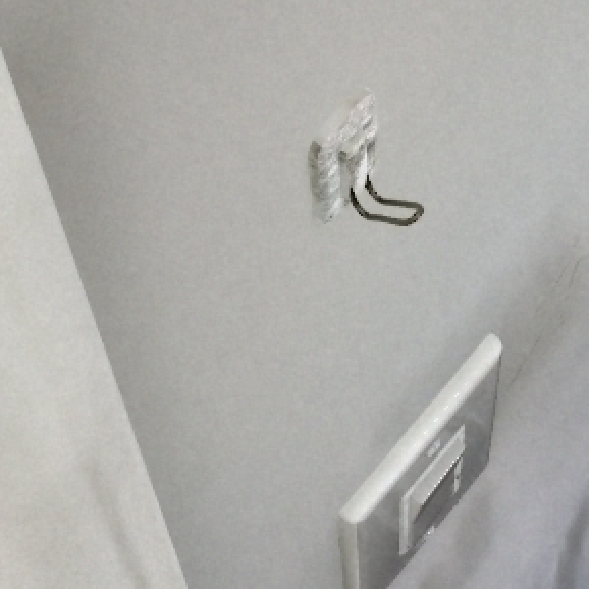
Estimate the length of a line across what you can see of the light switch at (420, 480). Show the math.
Actual span ≈ 8.2 cm
Edges: (342, 574), (497, 390)
Span in the image = √((497 - 342)² + (574 - 390)²) = 241 px
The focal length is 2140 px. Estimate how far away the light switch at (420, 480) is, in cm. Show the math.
Distance from the camera = focal length × actual span / span in the image = 2140 × 8.2 / 241 = 72.8 cm
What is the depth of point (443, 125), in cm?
52.5
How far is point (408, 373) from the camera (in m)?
0.647
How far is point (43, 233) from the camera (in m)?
0.334
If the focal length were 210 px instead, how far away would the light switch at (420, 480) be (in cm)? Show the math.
Distance from the camera = focal length × actual span / span in the image = 210 × 8.2 / 241 = 7.1 cm
